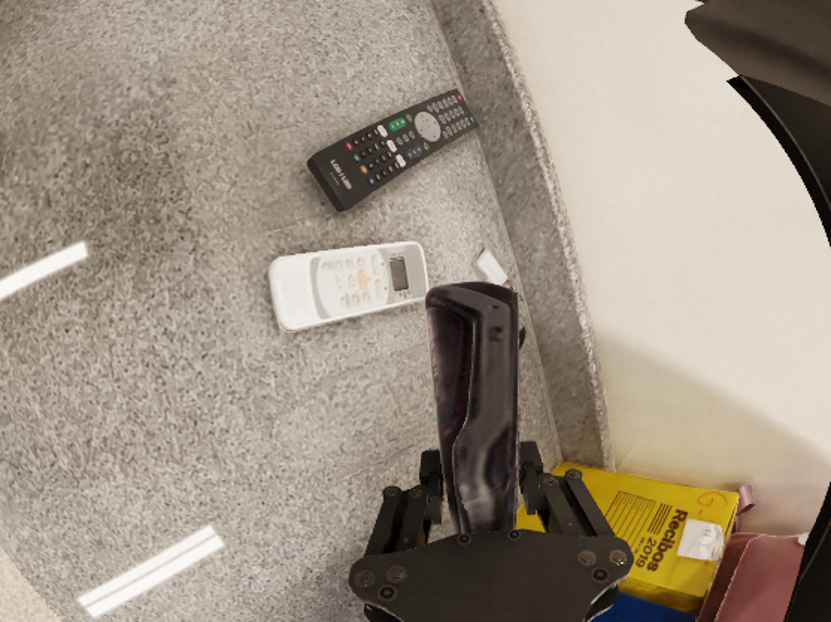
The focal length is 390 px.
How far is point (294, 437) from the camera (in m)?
0.27
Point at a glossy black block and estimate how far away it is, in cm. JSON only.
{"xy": [458, 330], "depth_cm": 21.6}
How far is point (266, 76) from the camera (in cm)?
24.3
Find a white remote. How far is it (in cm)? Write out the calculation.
Pixel: (358, 284)
Edges: (343, 249), (354, 317)
Apparent size = √((354 - 343)² + (317 - 249)²) = 69 px
Physical size ≈ 5.2 cm
Distance from the camera = focal length × physical size / apparent size = 390 × 5.2 / 69 = 29.4 cm
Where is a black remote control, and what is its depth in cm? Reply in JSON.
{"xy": [414, 137], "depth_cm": 31.9}
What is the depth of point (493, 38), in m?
0.34
